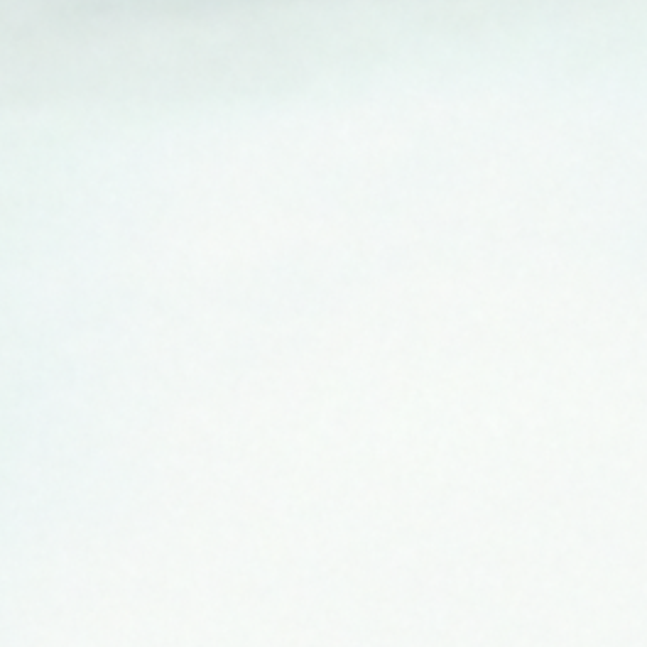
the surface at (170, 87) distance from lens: 1.68 m
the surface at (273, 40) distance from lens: 1.70 m
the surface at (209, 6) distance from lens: 1.72 m
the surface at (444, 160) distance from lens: 1.63 m
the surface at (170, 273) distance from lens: 1.58 m
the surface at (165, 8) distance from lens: 1.72 m
